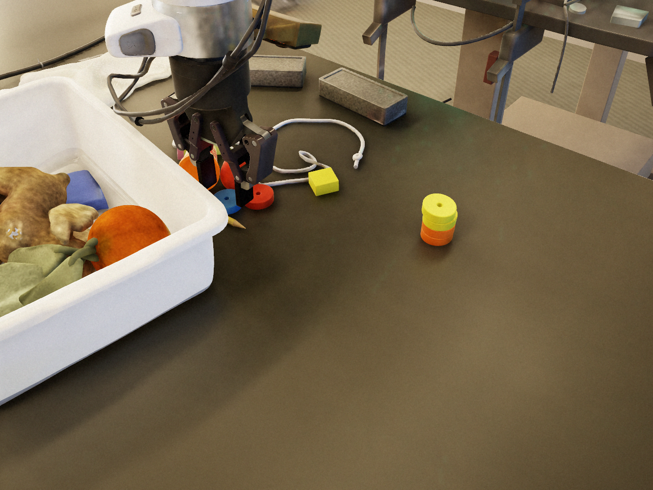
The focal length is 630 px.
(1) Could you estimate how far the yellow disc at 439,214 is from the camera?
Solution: 64.0 centimetres
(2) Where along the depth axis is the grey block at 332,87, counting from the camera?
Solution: 88.2 centimetres
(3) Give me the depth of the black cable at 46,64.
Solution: 98.7 centimetres
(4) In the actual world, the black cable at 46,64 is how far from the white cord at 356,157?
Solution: 54.7 centimetres
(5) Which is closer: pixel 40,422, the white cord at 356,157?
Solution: pixel 40,422
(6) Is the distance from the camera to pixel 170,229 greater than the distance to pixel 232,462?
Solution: yes
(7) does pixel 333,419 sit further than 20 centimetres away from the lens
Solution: yes
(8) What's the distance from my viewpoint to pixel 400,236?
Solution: 68.0 centimetres
